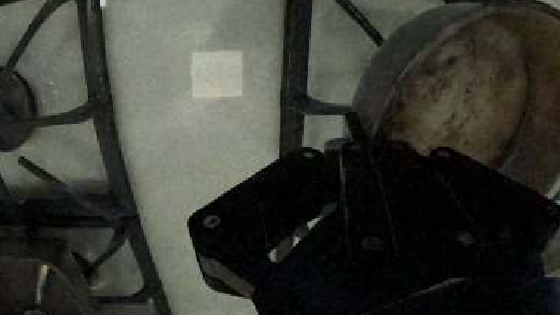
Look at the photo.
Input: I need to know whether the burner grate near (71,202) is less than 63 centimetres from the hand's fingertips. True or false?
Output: True
